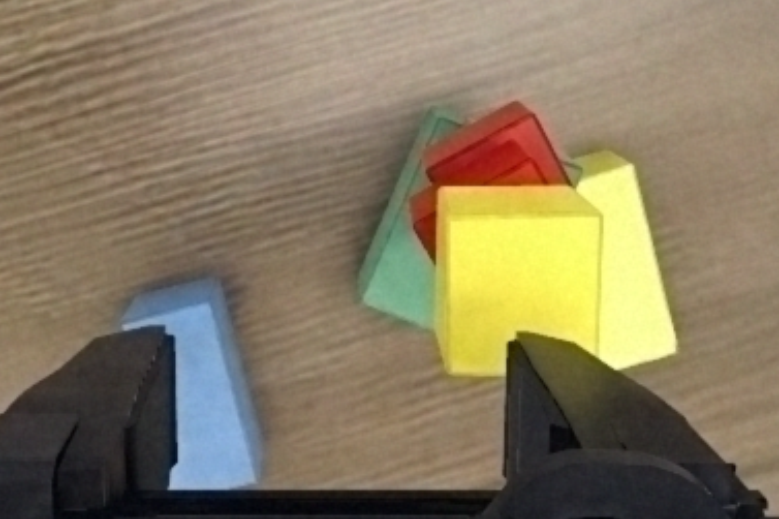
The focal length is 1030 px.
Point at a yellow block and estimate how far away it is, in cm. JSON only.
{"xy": [503, 278], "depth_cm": 18.6}
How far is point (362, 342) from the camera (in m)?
0.341
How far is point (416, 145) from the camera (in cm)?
32.0
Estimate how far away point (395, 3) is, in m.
0.322
